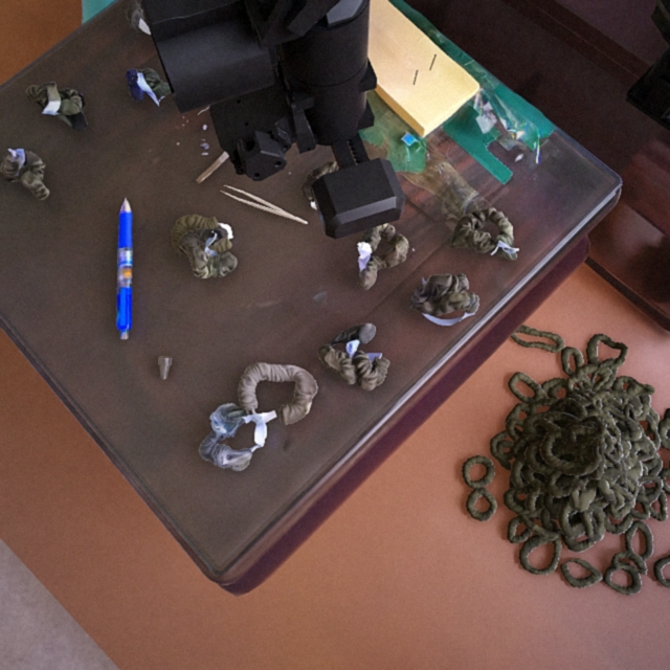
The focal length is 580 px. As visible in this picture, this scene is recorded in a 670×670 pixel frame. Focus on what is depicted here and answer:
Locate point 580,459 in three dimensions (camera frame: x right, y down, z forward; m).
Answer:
(0.422, 0.213, 0.995)

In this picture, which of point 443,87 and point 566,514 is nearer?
point 443,87

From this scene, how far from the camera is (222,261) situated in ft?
1.88

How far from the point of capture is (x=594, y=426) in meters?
1.03

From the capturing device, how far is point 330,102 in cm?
38.7

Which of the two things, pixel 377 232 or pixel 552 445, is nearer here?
pixel 377 232

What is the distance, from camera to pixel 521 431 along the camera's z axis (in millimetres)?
1122

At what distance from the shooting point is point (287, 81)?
15.26 inches

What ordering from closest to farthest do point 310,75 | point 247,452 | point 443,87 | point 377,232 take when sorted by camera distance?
point 310,75
point 247,452
point 377,232
point 443,87

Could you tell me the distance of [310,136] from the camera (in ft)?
1.35

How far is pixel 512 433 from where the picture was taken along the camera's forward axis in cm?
110.7

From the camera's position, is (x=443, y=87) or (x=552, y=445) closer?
(x=443, y=87)

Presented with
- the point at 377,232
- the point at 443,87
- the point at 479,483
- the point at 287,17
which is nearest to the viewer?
the point at 287,17

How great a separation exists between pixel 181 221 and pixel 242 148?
21.1cm

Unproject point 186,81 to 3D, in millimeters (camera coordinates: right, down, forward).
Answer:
(-84, -144, 327)

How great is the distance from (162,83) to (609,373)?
952 millimetres

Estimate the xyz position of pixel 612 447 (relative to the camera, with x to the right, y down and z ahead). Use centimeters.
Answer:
(47.0, 19.0, 97.9)

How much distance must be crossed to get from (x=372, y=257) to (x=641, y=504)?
0.83m

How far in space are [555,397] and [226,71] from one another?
967mm

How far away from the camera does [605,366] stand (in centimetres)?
114.4

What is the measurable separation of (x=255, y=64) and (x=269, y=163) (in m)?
0.08

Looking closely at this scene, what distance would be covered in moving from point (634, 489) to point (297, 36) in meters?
1.01

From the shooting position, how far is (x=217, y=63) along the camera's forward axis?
0.33 meters
